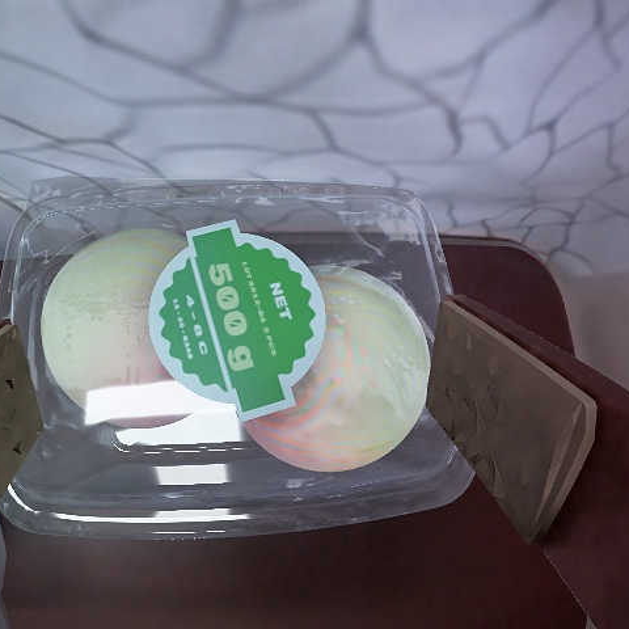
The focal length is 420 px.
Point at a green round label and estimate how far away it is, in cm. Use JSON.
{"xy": [240, 305], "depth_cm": 11.9}
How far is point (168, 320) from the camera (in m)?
0.117
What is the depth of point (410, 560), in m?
0.175
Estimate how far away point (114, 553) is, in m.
0.168
